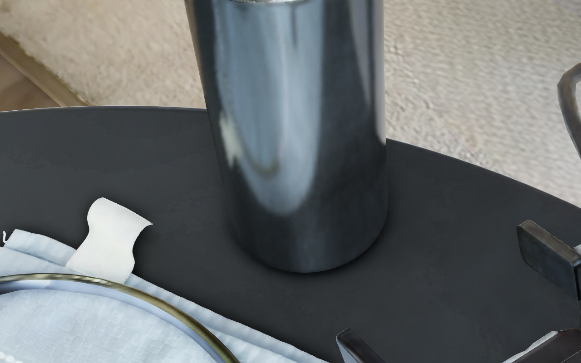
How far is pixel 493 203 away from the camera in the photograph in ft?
1.930

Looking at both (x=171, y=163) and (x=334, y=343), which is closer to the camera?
(x=334, y=343)

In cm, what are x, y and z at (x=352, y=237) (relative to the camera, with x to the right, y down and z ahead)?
(3.1, 2.8, 55.5)

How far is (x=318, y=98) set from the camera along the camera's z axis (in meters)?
0.465

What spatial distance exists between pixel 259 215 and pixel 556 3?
1294 mm

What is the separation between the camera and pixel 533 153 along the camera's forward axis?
1547 mm

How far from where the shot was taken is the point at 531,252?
0.471m

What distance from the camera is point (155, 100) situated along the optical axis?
166.7cm

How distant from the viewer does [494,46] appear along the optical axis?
167.6cm

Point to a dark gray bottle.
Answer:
(324, 136)

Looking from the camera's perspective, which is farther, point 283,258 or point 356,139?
point 283,258

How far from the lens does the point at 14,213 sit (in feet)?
2.001

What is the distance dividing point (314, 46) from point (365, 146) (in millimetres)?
84

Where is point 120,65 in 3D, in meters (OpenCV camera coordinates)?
(-0.265, -0.182, 1.718)

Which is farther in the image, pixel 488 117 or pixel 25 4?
pixel 25 4

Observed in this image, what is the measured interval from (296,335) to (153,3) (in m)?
1.319

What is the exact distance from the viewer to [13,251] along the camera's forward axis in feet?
1.917

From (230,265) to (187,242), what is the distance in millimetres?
29
